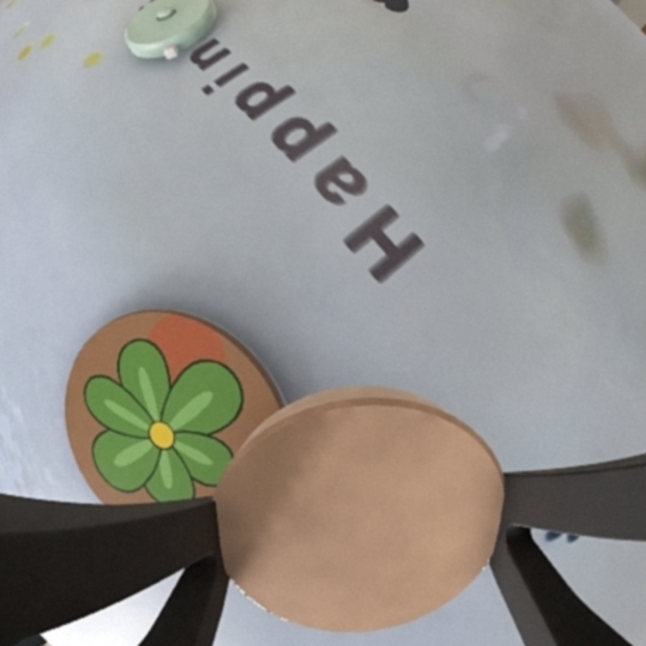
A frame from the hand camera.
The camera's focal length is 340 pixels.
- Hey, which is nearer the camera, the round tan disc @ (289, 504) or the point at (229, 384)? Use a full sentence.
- Between the round tan disc @ (289, 504) and the point at (229, 384), the one that comes first in depth is the round tan disc @ (289, 504).
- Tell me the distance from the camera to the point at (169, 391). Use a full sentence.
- The camera sees the point at (169, 391) at a depth of 11.1 centimetres.
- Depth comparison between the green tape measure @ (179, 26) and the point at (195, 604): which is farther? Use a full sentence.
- Between the green tape measure @ (179, 26) and the point at (195, 604), the greater distance from the camera belongs to the green tape measure @ (179, 26).
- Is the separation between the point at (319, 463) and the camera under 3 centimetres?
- No
